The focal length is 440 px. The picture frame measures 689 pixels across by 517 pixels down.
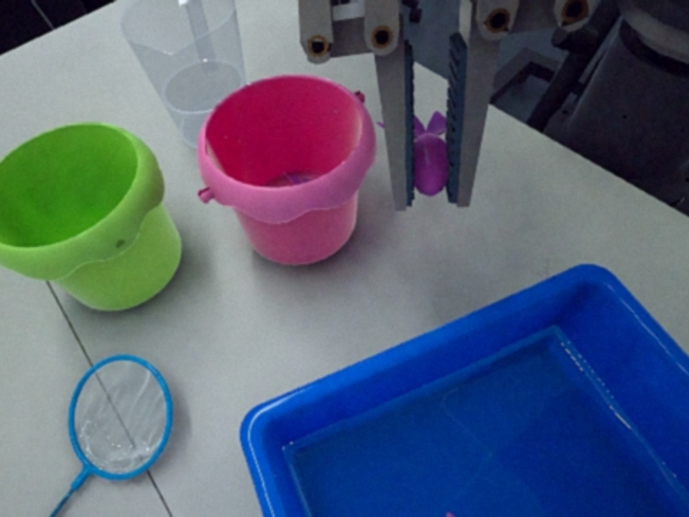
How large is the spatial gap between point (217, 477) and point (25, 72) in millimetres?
515

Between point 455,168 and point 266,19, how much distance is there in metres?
0.46

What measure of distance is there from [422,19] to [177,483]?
197.1cm

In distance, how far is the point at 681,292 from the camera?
1.040 ft

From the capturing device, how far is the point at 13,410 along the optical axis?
27.8 cm

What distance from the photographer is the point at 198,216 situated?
36.2cm

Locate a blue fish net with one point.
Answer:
(129, 420)

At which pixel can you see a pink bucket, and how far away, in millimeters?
[322, 115], 322 millimeters

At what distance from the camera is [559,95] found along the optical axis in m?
0.68

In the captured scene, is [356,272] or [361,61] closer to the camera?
[356,272]

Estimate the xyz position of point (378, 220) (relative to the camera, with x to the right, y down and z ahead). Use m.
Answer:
(0.026, -0.031, 0.355)

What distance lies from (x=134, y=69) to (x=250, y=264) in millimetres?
309

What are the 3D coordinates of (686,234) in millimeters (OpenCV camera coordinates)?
(246, -17, 341)

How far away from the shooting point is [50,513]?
9.70 inches

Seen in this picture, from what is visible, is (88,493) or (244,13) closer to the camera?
(88,493)

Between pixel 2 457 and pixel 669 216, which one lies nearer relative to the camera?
pixel 2 457

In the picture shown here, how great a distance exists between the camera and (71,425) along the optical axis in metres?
0.26

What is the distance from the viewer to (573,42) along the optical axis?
24.66 inches

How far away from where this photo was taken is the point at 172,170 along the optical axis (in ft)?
1.28

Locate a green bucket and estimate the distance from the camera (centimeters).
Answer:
[32,203], 29.5 centimeters
